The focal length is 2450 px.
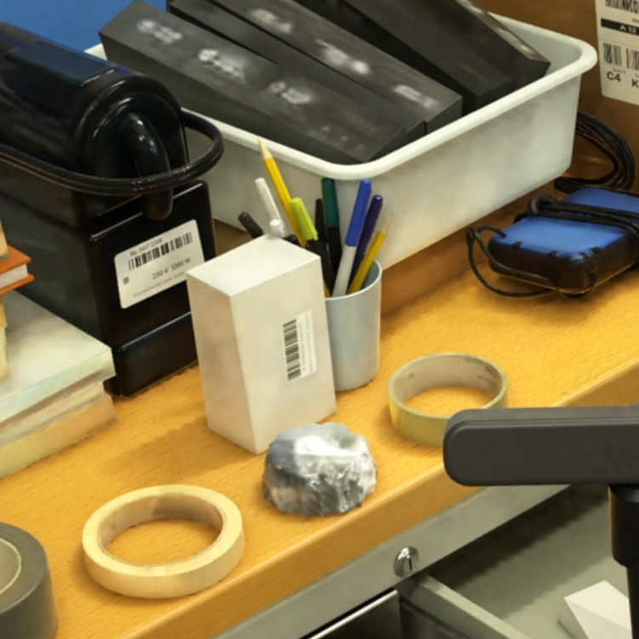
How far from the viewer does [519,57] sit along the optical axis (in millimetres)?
1813

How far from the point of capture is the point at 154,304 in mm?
1720

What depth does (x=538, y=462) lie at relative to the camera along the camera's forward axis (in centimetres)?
108.4

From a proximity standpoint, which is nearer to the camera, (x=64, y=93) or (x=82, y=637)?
(x=82, y=637)

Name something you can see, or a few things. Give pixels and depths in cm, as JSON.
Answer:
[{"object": "masking tape roll", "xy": [108, 521], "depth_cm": 157.1}, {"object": "book", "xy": [16, 459], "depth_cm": 165.7}, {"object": "white box", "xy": [246, 313], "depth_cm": 160.5}]

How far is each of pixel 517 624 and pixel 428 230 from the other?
0.287m

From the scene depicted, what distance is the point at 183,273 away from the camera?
67.83 inches

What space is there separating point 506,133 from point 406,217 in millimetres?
105

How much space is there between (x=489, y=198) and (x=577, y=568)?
27.7cm

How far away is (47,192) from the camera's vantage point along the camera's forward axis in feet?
5.535

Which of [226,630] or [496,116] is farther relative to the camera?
[496,116]

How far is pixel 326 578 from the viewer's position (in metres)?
1.583

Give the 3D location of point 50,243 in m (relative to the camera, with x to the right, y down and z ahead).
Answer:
(-0.188, -0.053, 1.705)

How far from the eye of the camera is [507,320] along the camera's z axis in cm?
177.6

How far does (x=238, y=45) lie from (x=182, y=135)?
136 millimetres

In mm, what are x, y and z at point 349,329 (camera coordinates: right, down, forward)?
(20, 7, 1681)

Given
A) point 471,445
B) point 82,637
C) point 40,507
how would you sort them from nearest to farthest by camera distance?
1. point 471,445
2. point 82,637
3. point 40,507

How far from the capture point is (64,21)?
231.2 cm
